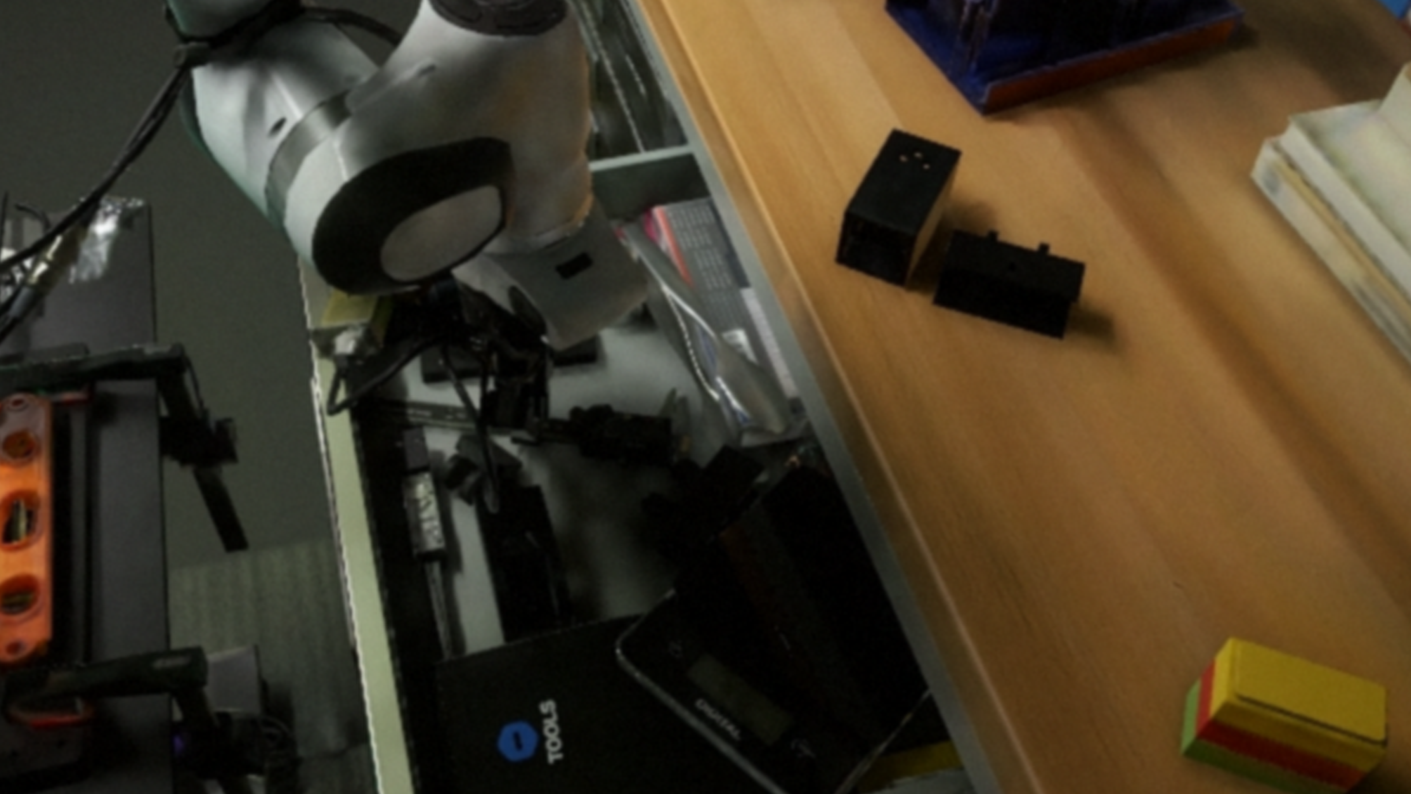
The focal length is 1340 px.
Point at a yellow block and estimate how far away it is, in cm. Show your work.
Pixel: (1355, 724)
Edges: (1288, 745), (1315, 664)
Apparent size = sqrt((1315 - 1288)**2 + (745 - 664)**2) = 85 px
True size ~ 3.6 cm
Distance = focal length * true size / apparent size = 1340 * 3.6 / 85 = 56.8 cm
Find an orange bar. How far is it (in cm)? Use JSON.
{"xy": [8, 573], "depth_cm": 79.2}
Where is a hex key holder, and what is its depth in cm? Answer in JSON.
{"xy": [1100, 22], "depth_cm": 93.1}
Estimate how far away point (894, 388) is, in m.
0.752
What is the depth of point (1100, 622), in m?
0.656
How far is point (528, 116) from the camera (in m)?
0.656
